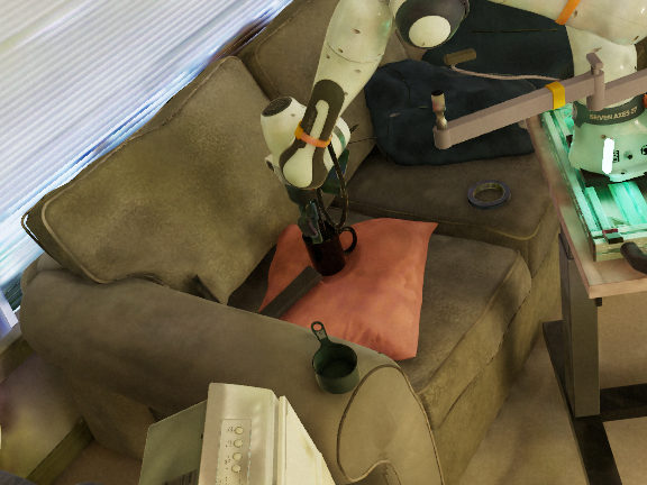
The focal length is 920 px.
the dark rectangular bar located at [294, 291] observed depth - 6.9ft
camera-nearest of the tape roll located at [472, 192] and pixel [130, 255] - pixel [130, 255]
sensor-to-pixel [128, 351] distance - 6.2ft
